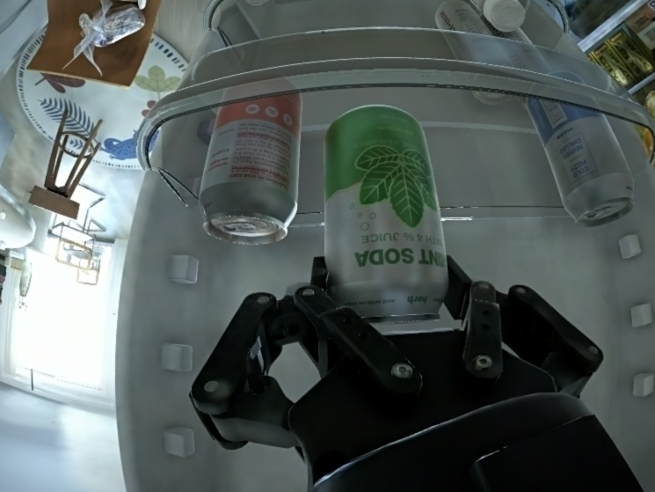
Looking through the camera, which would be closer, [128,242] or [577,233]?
[128,242]

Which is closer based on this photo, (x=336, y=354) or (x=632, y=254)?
(x=336, y=354)

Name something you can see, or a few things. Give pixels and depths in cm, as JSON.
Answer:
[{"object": "plastic bag", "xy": [129, 18], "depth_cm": 38.5}, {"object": "green soda can", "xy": [365, 269], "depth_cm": 12.3}, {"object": "stool", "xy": [52, 199], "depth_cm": 111.2}]

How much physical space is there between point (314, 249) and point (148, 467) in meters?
0.206

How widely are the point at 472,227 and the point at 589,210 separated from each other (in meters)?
0.101

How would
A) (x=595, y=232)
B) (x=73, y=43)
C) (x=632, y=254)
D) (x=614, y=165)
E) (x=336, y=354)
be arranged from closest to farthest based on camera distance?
(x=336, y=354)
(x=614, y=165)
(x=632, y=254)
(x=595, y=232)
(x=73, y=43)

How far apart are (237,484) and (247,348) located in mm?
197

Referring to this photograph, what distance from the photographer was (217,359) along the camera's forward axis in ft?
0.255

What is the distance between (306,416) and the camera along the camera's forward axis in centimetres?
6.4

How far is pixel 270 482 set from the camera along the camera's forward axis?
174mm

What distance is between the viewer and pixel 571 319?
0.598 ft

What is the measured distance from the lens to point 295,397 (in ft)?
0.646

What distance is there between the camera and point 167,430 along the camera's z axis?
0.143m

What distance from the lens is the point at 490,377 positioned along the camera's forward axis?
6.4 cm

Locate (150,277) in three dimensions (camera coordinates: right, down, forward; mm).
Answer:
(-114, 20, 160)

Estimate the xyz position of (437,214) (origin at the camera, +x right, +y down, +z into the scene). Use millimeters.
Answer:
(56, -16, 138)

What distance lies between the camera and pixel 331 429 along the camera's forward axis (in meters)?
0.060

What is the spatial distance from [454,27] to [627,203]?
9.78 inches
